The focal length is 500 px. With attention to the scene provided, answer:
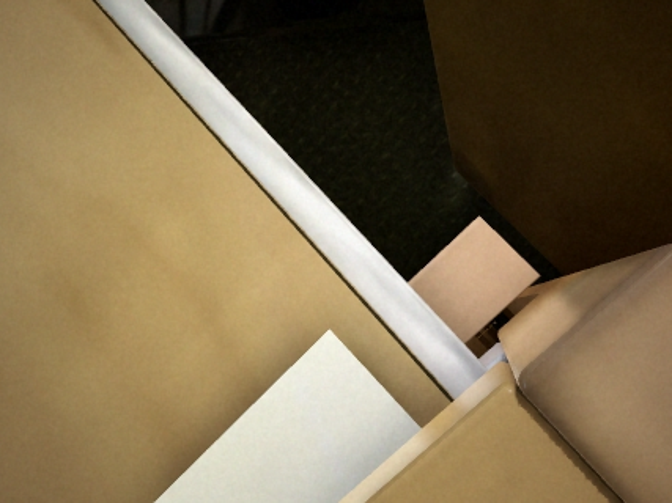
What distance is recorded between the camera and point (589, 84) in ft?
0.695

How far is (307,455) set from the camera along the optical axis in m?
0.080

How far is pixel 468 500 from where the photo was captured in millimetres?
46

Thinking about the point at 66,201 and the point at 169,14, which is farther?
the point at 169,14

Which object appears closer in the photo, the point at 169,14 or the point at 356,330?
the point at 356,330

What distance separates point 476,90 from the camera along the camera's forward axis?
13.54 inches

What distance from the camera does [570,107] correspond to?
0.245 metres

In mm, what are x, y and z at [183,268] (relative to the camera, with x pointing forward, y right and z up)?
(99, -30, -3)

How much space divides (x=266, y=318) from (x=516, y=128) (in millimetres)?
294

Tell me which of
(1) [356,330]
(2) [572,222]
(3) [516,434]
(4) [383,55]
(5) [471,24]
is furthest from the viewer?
(4) [383,55]

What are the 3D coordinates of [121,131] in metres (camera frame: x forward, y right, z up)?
(0.106, -0.044, 0.025)

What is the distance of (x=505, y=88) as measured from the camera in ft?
0.971

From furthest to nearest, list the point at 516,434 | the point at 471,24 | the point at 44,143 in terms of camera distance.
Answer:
the point at 471,24 > the point at 44,143 > the point at 516,434

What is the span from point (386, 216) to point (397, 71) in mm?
236

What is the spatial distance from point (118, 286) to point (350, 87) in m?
0.779

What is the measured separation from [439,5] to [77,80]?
226mm

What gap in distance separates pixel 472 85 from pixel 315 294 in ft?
0.967

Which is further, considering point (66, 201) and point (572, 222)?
point (572, 222)

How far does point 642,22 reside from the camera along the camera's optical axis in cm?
15.5

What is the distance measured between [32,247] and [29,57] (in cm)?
4.3

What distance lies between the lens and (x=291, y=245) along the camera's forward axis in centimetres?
9.3

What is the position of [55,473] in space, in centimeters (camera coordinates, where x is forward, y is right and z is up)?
(10.3, -5.6, -4.5)

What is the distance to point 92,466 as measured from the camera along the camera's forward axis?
0.101 meters
